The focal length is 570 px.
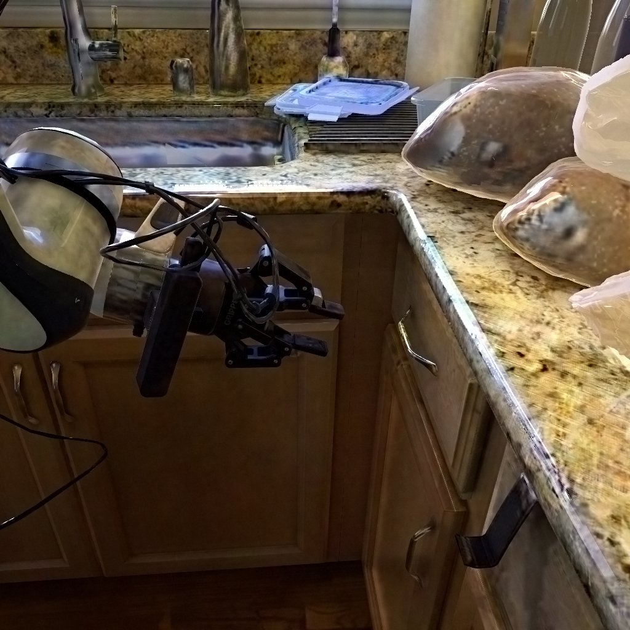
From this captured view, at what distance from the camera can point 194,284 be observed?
458 mm

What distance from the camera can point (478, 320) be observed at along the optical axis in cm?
45.0

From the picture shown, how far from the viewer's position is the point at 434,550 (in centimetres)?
61.2

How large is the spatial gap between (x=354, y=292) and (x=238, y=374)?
0.721ft

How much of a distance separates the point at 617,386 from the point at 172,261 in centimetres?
38.8

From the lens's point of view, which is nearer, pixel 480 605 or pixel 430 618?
pixel 480 605

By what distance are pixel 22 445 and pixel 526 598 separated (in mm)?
808

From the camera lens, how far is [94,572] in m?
1.095

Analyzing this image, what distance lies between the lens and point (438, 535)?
593mm

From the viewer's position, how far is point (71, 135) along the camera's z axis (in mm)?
444

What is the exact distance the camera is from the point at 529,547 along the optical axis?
38.7 cm

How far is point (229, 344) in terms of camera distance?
0.598 meters

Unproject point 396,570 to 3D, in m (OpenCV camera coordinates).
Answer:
(0.122, 0.381, 0.853)

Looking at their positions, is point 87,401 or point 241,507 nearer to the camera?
point 87,401

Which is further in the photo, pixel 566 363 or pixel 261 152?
pixel 261 152

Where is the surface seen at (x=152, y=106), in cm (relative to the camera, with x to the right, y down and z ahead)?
(-30.1, -38.7, 106.0)

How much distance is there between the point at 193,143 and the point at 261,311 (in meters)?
0.636
